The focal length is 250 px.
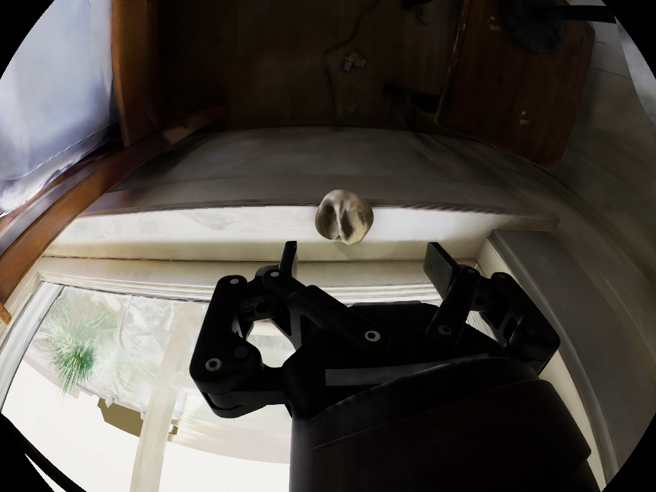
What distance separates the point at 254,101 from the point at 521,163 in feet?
3.165

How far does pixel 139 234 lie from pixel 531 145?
738 mm

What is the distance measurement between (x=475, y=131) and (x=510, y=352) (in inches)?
17.50

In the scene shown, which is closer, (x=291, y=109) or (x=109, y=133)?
(x=109, y=133)

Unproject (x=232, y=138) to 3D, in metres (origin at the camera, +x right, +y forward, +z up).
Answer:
(-0.308, 0.725, 0.347)

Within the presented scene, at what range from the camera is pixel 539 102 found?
1.071ft

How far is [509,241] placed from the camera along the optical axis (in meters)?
0.283

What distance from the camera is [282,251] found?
32.0cm

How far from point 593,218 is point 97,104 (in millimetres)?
1091

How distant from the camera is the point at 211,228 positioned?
29.5 cm

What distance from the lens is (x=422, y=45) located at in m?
0.645

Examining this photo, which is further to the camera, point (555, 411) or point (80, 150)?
point (80, 150)

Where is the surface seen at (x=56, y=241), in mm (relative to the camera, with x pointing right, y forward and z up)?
(-534, 292, 9)

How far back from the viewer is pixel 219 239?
1.002ft

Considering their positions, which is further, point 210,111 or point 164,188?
point 210,111

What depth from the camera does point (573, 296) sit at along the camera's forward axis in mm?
199

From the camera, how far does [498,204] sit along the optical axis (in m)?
0.369

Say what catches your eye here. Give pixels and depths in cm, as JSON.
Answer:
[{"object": "bedside table", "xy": [538, 112], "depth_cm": 34.0}]
